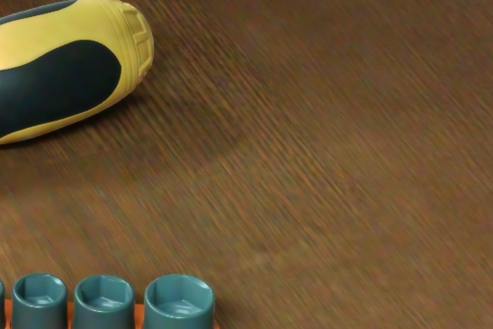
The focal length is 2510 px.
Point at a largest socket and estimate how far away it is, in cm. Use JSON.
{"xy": [176, 323], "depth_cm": 54.3}
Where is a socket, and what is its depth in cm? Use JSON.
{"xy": [94, 317], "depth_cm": 54.4}
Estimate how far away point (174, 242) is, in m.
0.60
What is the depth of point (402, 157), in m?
0.63
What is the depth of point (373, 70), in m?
0.66
